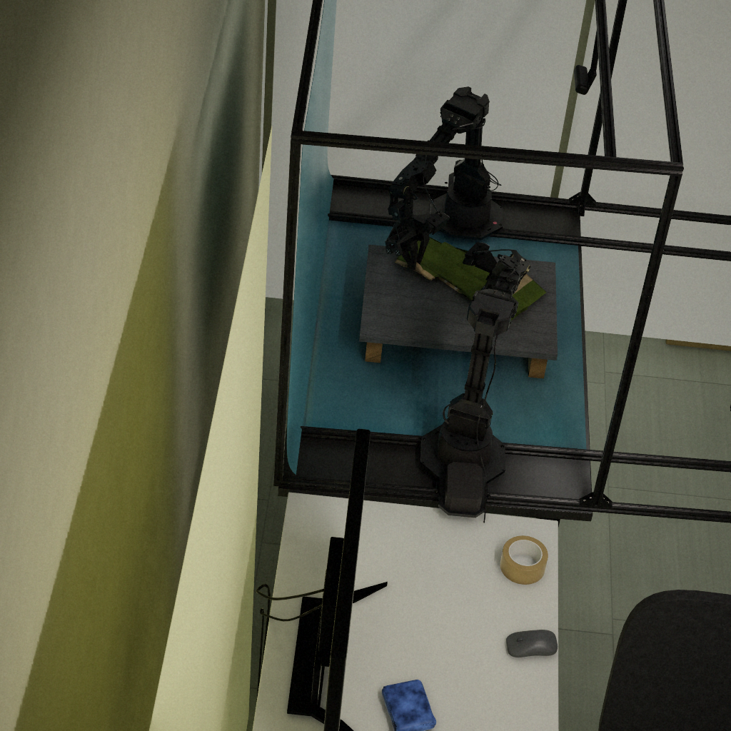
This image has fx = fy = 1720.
Taking depth into account, what's the distance between the blue rectangular block near column 415, row 711 and the tape roll near column 511, row 572?
a. 83 centimeters b. 45 centimeters
-> b
At what distance from the camera does the blue rectangular block near column 415, row 711 appear?
a. 233 centimeters b. 360 centimeters c. 98 centimeters d. 151 centimeters
-> b
What's the distance to the computer monitor near column 331, row 633 from the camera position?
a. 351 centimeters b. 686 centimeters
-> a
Distance to point column 640, row 557 exceeds distance to the tape roll near column 511, row 572 by how much?
a. 240 centimeters b. 160 centimeters c. 106 centimeters d. 70 centimeters
-> c
